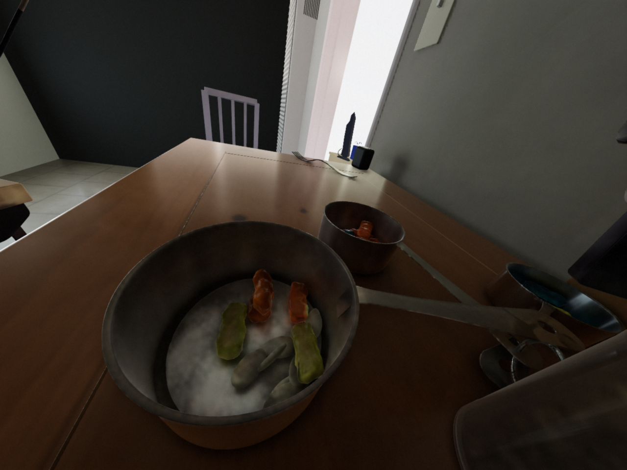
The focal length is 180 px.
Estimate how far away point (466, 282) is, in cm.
17.3
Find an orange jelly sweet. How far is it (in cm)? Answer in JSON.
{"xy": [267, 292], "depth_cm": 9.6}
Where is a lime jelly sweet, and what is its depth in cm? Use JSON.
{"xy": [235, 320], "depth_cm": 8.9}
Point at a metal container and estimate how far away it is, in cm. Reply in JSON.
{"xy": [364, 261], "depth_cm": 14.0}
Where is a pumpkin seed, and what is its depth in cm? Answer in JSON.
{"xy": [256, 357], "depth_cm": 8.2}
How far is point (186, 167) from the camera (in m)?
0.263
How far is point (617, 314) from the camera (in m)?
0.132
